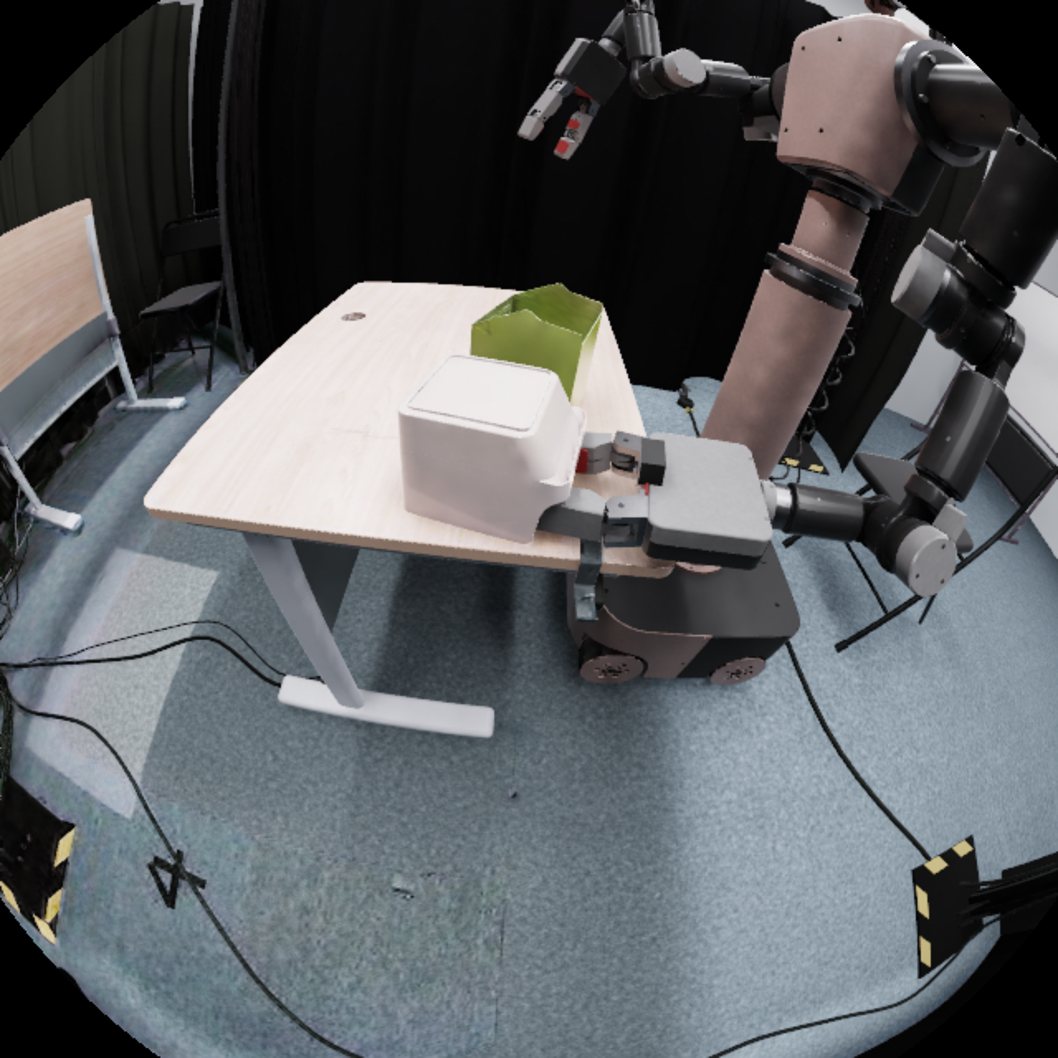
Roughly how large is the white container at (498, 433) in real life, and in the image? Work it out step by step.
Real size: about 16.0 cm
Edges: (398, 423), (574, 466)
Apparent size = sqrt((574 - 398)^2 + (466 - 423)^2) = 181 px
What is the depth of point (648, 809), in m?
0.77
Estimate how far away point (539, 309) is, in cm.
55.5
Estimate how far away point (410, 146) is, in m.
1.22
